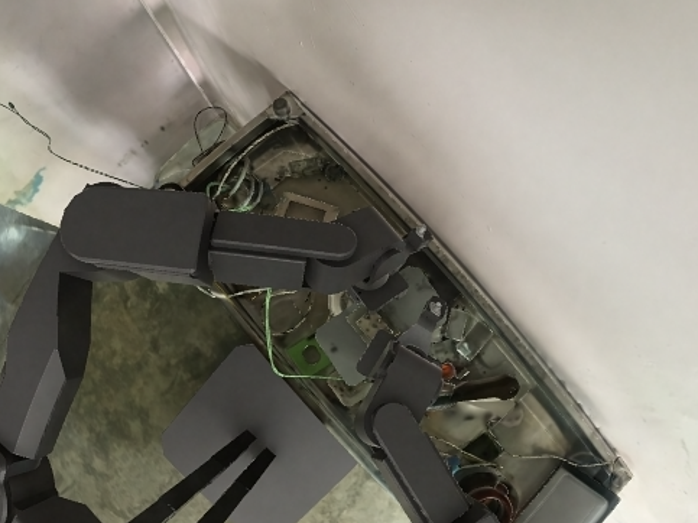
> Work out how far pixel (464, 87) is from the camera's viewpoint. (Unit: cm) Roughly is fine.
33
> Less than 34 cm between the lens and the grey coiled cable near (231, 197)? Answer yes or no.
no
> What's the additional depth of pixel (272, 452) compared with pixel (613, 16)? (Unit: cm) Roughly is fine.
114
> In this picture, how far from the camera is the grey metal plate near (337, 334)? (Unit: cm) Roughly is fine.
62
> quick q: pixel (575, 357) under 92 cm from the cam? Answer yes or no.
yes
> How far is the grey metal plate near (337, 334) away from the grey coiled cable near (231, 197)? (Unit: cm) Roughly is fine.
36
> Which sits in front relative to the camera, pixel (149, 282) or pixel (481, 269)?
pixel (481, 269)
